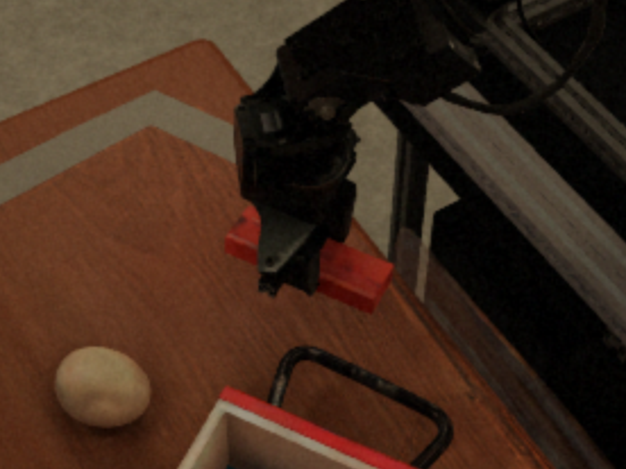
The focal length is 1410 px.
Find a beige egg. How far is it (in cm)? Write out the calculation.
Position in the image: (94, 402)
Edge pixels: (54, 387), (149, 387)
Size in the image = 149 − 54 = 95 px
Physical size ≈ 5.3 cm
Distance = focal length × physical size ÷ size in the image = 1410 × 5.3 ÷ 95 = 78.7 cm
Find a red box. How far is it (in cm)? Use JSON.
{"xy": [354, 270], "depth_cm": 78.0}
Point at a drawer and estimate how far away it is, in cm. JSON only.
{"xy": [239, 420], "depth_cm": 70.1}
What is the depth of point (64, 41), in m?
1.966
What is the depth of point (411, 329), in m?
0.833
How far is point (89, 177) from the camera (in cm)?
92.0
